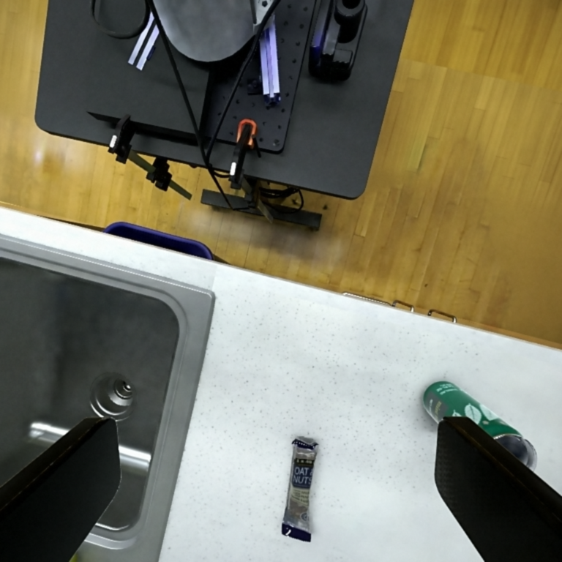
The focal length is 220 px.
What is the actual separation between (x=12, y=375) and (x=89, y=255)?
35.5cm

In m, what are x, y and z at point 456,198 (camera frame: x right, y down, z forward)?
(0.879, -0.413, 1.102)

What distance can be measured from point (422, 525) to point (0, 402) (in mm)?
799

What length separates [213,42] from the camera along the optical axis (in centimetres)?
29.8

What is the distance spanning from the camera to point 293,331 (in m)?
0.331

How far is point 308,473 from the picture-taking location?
0.326m

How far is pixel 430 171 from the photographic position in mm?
1100

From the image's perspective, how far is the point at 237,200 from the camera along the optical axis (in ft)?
3.573

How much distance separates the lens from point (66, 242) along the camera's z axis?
0.342 meters

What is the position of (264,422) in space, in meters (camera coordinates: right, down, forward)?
(-0.026, 0.222, 0.345)

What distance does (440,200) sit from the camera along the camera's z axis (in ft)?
3.634

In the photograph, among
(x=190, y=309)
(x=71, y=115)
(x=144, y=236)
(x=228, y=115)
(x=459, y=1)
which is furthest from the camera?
(x=459, y=1)

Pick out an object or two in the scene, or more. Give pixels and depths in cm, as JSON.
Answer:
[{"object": "wrapped snack bar", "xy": [300, 477], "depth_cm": 32.7}]

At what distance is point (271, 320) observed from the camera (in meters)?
0.332

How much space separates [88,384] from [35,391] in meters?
0.107

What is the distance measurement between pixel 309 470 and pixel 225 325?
0.816ft

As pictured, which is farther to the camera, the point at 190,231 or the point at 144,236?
the point at 190,231

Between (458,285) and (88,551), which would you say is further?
(458,285)
